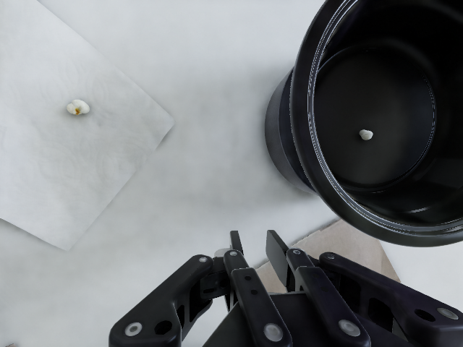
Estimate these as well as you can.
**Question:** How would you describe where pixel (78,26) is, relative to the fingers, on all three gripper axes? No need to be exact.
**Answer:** left by 6 inches, up by 8 inches, forward by 2 inches

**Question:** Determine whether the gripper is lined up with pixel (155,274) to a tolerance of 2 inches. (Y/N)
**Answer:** N

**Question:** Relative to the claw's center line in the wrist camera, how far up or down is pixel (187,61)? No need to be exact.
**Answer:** up by 7 inches

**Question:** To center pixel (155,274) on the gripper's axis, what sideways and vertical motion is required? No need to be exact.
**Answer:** left by 4 inches, down by 2 inches

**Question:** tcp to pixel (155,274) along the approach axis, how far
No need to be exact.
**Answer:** approximately 2 inches

